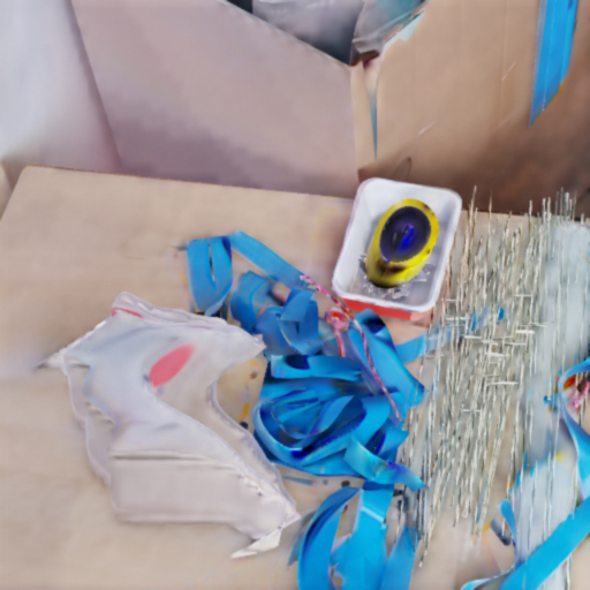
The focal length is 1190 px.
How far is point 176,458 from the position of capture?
1.077m

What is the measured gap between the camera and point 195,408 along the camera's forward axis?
1.198 m

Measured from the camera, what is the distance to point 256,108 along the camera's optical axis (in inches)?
56.91

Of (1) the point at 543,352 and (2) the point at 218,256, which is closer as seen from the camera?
(1) the point at 543,352

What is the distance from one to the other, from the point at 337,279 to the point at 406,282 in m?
0.085

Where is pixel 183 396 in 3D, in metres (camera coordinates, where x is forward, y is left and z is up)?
(1.187, 0.111, -0.102)

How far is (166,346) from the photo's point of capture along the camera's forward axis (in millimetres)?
1132

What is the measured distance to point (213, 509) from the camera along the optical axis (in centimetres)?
115.4

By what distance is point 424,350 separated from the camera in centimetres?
127.3

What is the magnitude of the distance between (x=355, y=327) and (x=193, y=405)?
0.206 meters

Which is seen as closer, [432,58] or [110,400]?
[110,400]

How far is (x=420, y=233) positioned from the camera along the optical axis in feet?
4.323

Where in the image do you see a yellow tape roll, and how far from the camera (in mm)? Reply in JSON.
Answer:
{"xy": [402, 235], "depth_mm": 1317}

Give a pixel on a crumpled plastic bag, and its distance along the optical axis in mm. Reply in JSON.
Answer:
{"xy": [149, 440], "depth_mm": 1078}

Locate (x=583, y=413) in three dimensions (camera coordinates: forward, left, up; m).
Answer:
(1.217, -0.295, -0.121)

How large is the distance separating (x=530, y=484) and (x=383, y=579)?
0.180 metres

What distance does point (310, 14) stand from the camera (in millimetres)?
1305

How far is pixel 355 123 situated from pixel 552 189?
0.691 meters

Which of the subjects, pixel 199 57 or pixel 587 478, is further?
pixel 199 57
